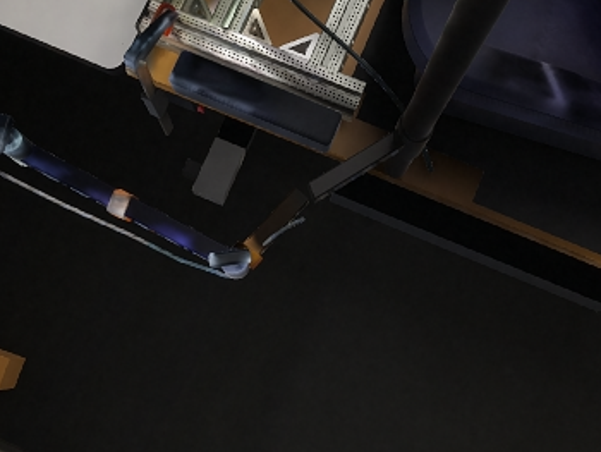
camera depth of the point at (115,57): 0.804 meters
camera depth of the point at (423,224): 1.307 meters
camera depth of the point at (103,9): 0.813 meters
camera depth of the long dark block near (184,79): 0.753 meters
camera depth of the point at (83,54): 0.803 meters
